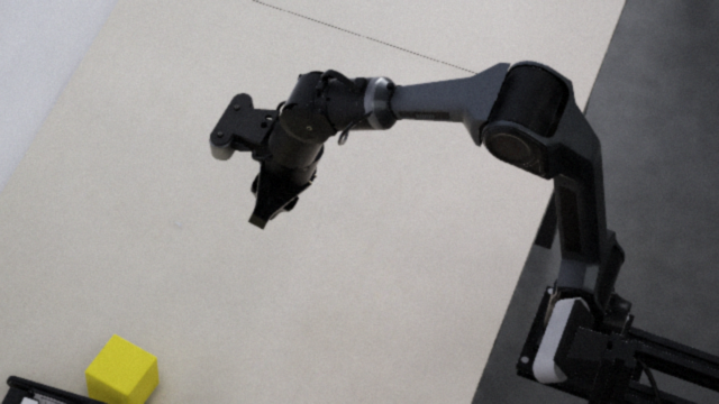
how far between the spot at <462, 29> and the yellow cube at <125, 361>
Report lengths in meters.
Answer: 0.71 m
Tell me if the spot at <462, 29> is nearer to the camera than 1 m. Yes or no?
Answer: no
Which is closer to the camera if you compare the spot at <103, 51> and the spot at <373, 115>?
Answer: the spot at <373, 115>
